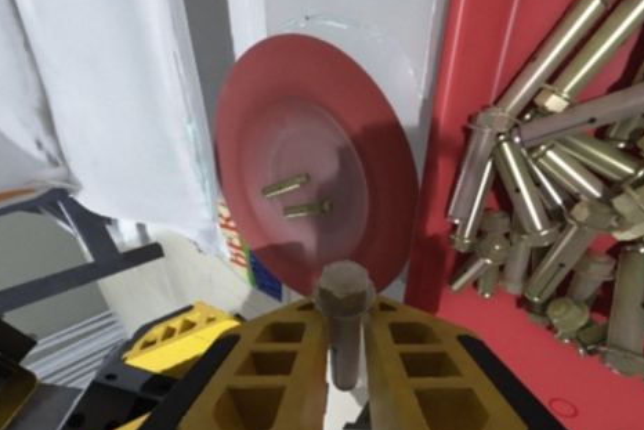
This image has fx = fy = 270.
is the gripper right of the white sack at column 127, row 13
Yes.
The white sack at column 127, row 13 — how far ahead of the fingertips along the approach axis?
Around 6.6 inches.
